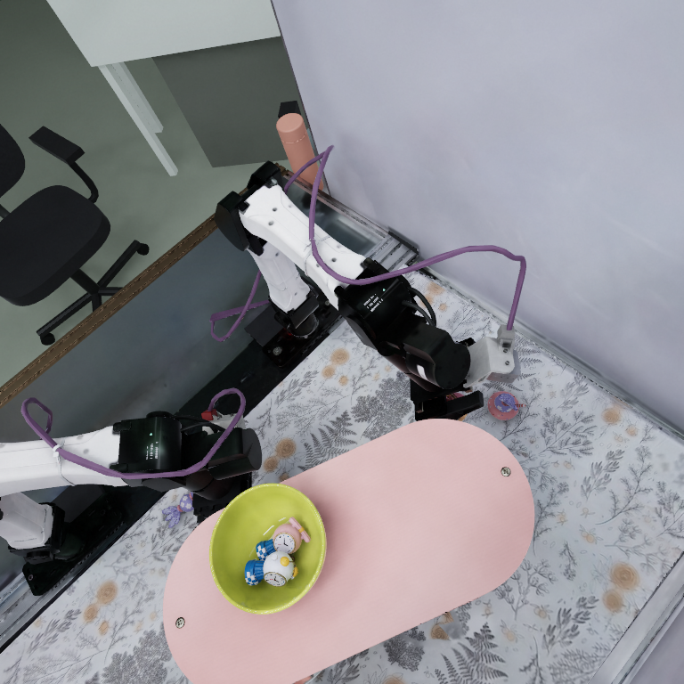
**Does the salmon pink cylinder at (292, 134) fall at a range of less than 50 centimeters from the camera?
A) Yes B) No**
B) No

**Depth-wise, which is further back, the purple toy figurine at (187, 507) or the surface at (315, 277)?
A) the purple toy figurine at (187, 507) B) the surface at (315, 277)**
A) the purple toy figurine at (187, 507)

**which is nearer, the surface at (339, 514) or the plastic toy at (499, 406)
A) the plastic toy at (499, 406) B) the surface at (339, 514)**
B) the surface at (339, 514)

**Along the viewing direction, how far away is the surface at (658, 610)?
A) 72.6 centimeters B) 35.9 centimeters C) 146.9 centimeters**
A) 72.6 centimeters

